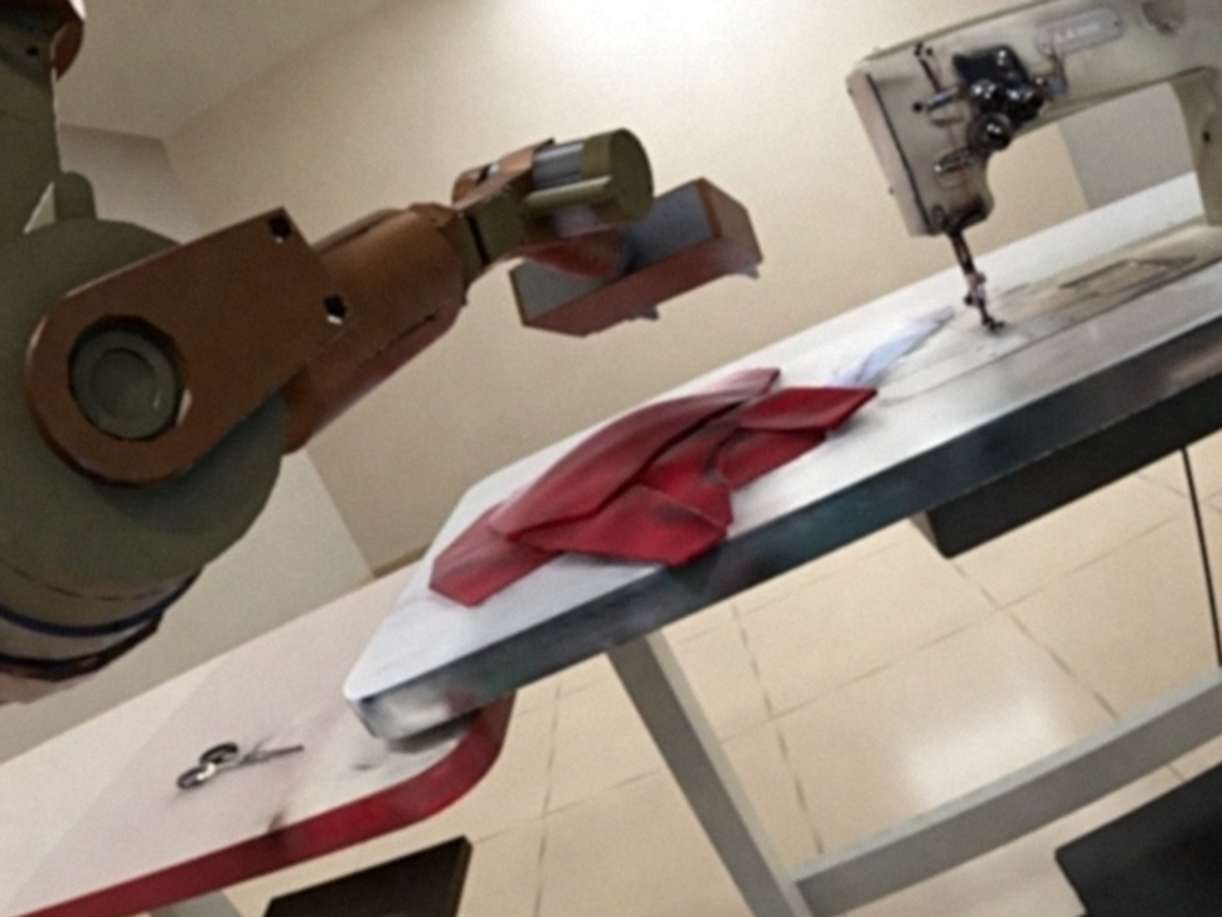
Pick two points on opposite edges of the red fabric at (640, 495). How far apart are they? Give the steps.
True span ~ 28.1 cm
Endpoints: (461, 605), (820, 386)
Span in the image = sqrt((820 - 461)**2 + (605 - 386)**2) = 421 px
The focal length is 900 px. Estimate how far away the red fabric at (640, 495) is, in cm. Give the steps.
Distance from the camera = focal length * true span / span in the image = 900 * 28.1 / 421 = 60.1 cm
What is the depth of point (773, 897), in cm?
87.8
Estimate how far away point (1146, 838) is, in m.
0.965
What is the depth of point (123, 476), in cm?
10.6
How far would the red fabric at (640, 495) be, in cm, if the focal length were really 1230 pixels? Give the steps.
Distance from the camera = focal length * true span / span in the image = 1230 * 28.1 / 421 = 82.1 cm
